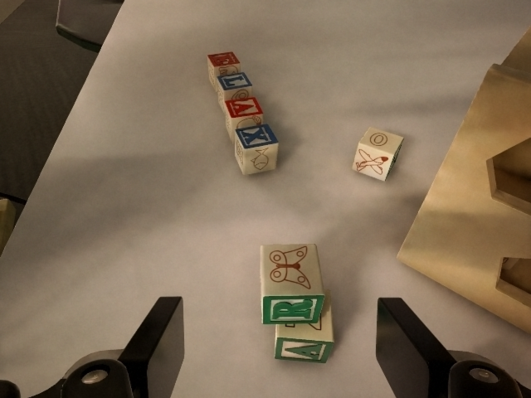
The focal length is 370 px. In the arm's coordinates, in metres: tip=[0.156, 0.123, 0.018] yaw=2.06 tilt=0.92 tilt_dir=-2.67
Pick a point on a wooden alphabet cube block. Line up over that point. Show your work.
Wooden alphabet cube block: pixel (300, 270)
Where the gripper would land: below the picture
Offset right in the picture ≈ 0.014 m
Offset up in the picture ≈ 0.043 m
Picture right, in the arm's axes = (cos(yaw), sin(yaw)) = (cos(2.06), sin(2.06)) = (-0.470, 0.883)
Picture up, in the arm's axes = (-sin(yaw), cos(yaw)) = (-0.883, -0.470)
Move = offset right · picture right + offset up · picture up = 0.014 · (-0.470, 0.883) + 0.043 · (-0.883, -0.470) = (-0.045, -0.008) m
Goal = tip + move = (0.156, 0.123) + (-0.045, -0.008) = (0.111, 0.115) m
Length of the move = √((-0.045)² + (-0.008)²) = 0.046 m
Lined up before the move (within 0.02 m)? 0.046 ≥ 0.02, so no
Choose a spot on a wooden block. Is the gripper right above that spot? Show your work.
Wooden block: pixel (310, 342)
Where the gripper would land: below the picture
Offset right in the picture ≈ 0.020 m
Offset up in the picture ≈ 0.021 m
Picture right, in the arm's axes = (cos(yaw), sin(yaw)) = (cos(2.06), sin(2.06)) = (-0.470, 0.883)
Picture up, in the arm's axes = (-sin(yaw), cos(yaw)) = (-0.883, -0.470)
Move = offset right · picture right + offset up · picture up = 0.020 · (-0.470, 0.883) + 0.021 · (-0.883, -0.470) = (-0.028, 0.008) m
Goal = tip + move = (0.156, 0.123) + (-0.028, 0.008) = (0.128, 0.131) m
Length of the move = √((-0.028)² + 0.008²) = 0.029 m
Lined up (within 0.02 m)? 0.029 ≥ 0.02, so no
